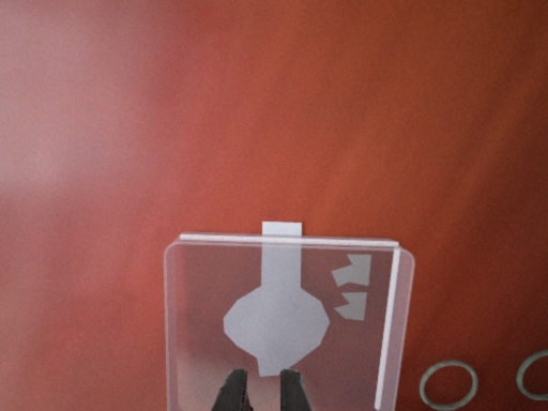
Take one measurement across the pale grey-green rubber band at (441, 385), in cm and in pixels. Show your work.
Physical span ≈ 2.1 cm
Endpoints: (419, 385), (478, 385)
Span in pixels = 478 - 419 = 59 px
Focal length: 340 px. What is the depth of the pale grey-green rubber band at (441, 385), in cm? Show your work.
Distance from the camera = focal length · physical span / span in pixels = 340 · 2.1 / 59 = 12.1 cm
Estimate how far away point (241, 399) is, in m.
0.079
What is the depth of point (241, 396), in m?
0.080
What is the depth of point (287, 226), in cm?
10.1
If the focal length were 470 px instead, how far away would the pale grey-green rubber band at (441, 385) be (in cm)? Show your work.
Distance from the camera = focal length · physical span / span in pixels = 470 · 2.1 / 59 = 16.7 cm
